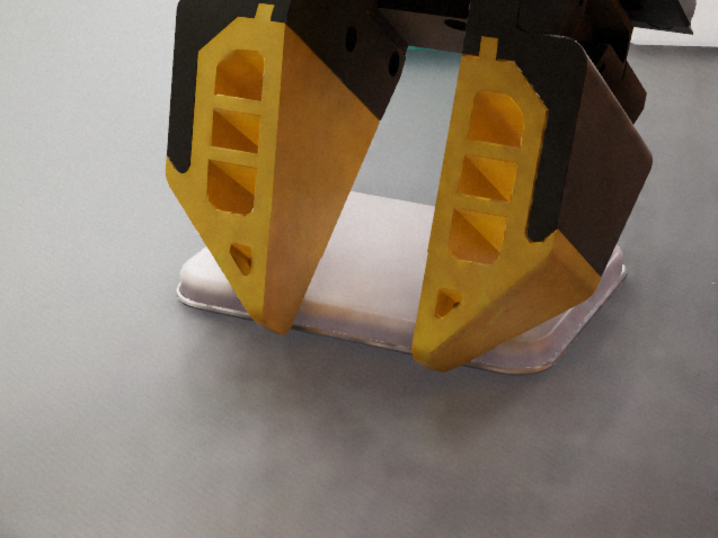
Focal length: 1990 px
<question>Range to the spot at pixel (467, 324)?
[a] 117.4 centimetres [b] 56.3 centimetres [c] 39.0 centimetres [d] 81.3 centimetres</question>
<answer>[c] 39.0 centimetres</answer>
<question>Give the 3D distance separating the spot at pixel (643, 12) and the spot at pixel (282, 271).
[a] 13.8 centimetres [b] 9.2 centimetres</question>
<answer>[b] 9.2 centimetres</answer>
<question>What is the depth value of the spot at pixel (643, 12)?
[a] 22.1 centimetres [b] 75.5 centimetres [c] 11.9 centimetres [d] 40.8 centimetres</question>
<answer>[d] 40.8 centimetres</answer>
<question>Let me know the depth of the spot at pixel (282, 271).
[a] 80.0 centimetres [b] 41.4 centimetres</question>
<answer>[b] 41.4 centimetres</answer>
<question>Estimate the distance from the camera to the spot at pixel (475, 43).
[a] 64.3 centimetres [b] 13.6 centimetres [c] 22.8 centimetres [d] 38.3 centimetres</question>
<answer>[d] 38.3 centimetres</answer>
